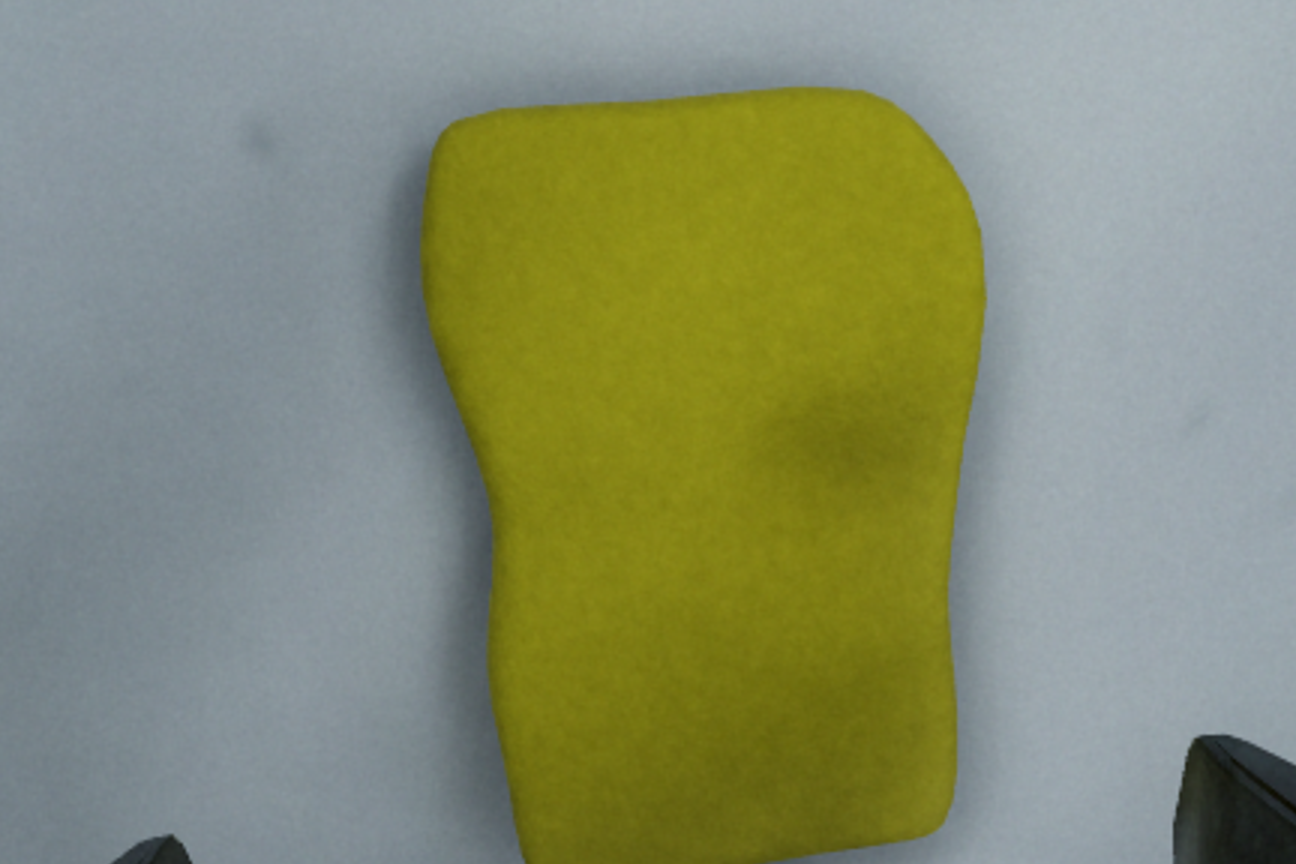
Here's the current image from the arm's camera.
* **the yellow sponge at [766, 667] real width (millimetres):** 56
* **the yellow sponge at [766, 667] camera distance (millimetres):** 141
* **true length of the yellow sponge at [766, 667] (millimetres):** 90
